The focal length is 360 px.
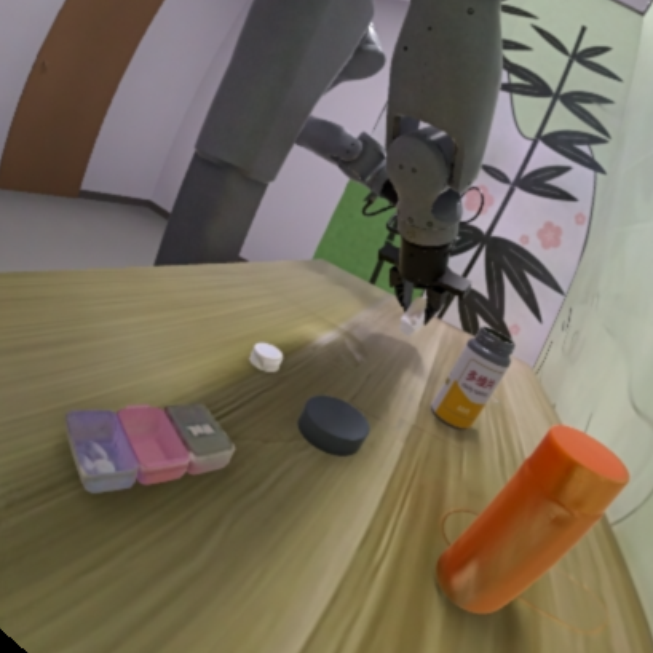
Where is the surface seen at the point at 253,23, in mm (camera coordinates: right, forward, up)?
(-125, 387, 443)

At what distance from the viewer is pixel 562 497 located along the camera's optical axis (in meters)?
0.119

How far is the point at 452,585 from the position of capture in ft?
0.492

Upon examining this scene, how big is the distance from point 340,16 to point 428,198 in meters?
0.372

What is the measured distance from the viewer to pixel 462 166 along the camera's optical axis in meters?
0.303

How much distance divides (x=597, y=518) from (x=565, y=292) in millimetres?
752

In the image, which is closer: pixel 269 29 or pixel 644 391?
pixel 644 391

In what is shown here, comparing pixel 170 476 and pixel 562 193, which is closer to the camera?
pixel 170 476

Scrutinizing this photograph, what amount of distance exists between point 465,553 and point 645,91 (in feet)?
2.897

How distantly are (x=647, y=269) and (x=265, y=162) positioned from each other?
1.976ft

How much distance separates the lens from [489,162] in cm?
70.4

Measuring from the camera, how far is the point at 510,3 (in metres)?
0.563

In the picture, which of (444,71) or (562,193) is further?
(562,193)

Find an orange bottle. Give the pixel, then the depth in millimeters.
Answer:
[481,583], 138 millimeters

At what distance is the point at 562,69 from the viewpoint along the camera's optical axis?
56.7 cm

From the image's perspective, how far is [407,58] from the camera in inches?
9.68

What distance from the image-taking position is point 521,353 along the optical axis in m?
0.788

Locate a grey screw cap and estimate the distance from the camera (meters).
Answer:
(324, 412), 0.260 meters

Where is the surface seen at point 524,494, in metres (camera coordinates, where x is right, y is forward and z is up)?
(0.086, 0.135, -0.082)
